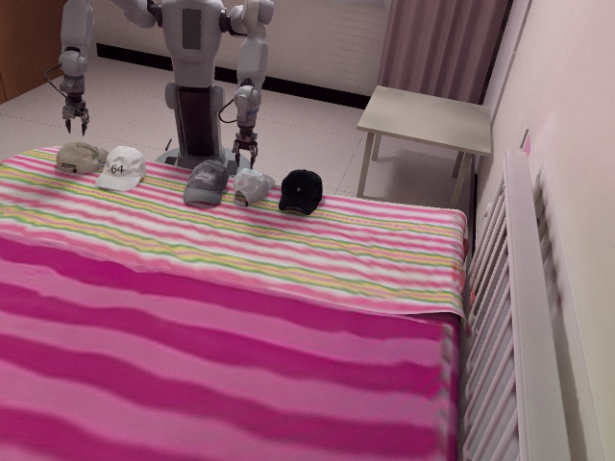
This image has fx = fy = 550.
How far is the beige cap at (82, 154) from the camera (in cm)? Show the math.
Real size ≈ 13.3 cm
Opposite edges: (82, 142), (82, 172)
Apparent size = 172 − 142 = 30 px
Distance = focal length × real size ÷ apparent size = 550 × 13.3 ÷ 30 = 243.8 cm
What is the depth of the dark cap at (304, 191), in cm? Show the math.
Real size ≈ 17.7 cm
Opposite edges: (281, 188), (322, 194)
Apparent size = √((322 − 281)² + (194 − 188)²) = 41 px
Distance = focal length × real size ÷ apparent size = 550 × 17.7 ÷ 41 = 237.4 cm
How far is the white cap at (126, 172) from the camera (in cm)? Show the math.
Real size ≈ 16.3 cm
Opposite edges: (105, 163), (140, 178)
Apparent size = √((140 − 105)² + (178 − 163)²) = 38 px
Distance = focal length × real size ÷ apparent size = 550 × 16.3 ÷ 38 = 235.9 cm
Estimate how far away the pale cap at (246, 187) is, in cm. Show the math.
Real size ≈ 15.3 cm
Opposite edges: (232, 184), (267, 192)
Apparent size = √((267 − 232)² + (192 − 184)²) = 36 px
Distance = focal length × real size ÷ apparent size = 550 × 15.3 ÷ 36 = 233.8 cm
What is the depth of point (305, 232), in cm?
209.1
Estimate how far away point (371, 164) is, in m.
3.788
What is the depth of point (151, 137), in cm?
378.4
